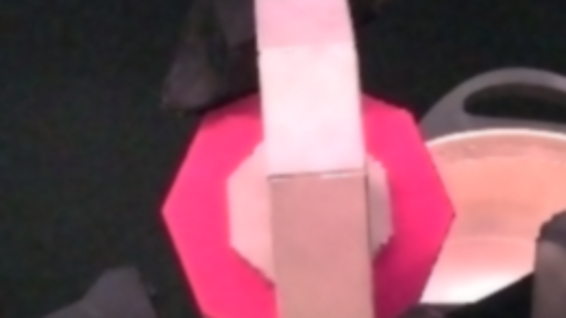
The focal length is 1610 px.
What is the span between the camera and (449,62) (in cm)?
42.0

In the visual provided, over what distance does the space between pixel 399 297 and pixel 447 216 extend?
0.039 ft

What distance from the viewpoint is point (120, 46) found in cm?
42.3

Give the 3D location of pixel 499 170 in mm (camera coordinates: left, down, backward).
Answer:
(-50, 3, -372)

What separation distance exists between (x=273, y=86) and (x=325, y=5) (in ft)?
0.045

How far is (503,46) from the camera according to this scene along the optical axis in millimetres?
421

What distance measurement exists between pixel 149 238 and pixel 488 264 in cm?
8.6

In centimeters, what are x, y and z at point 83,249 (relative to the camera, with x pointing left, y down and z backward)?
(5.0, 2.3, -40.9)

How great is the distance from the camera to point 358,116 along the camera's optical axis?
5.69 inches

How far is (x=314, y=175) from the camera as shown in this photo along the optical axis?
0.144 metres

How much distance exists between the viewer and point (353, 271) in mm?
147

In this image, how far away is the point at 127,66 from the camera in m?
0.422

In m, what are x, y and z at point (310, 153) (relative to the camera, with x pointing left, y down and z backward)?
(-0.002, 0.000, -0.144)

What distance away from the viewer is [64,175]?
1.360 ft

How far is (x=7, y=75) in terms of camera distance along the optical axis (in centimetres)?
42.2
